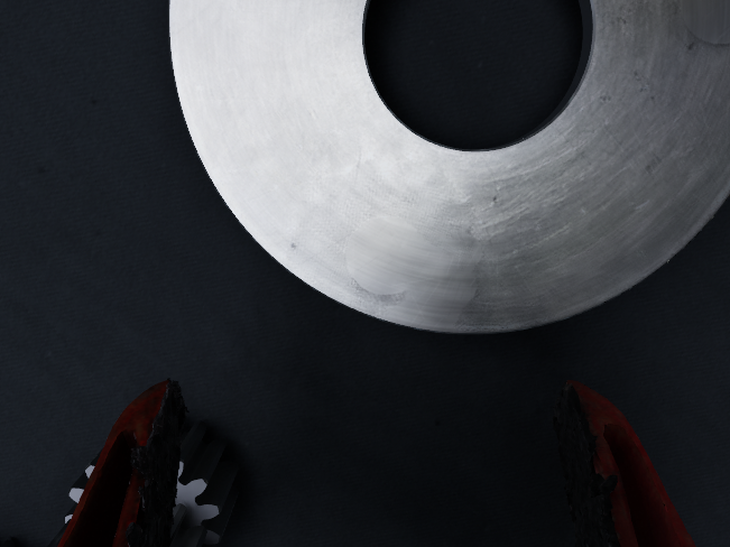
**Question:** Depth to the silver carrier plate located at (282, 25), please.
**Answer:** roughly 14.7 centimetres

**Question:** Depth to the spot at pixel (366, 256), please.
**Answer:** roughly 15.6 centimetres

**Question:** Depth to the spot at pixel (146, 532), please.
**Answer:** roughly 9.2 centimetres

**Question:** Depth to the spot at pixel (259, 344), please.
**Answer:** roughly 19.6 centimetres

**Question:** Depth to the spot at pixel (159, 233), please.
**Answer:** roughly 19.0 centimetres

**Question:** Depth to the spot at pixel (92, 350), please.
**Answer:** roughly 19.7 centimetres

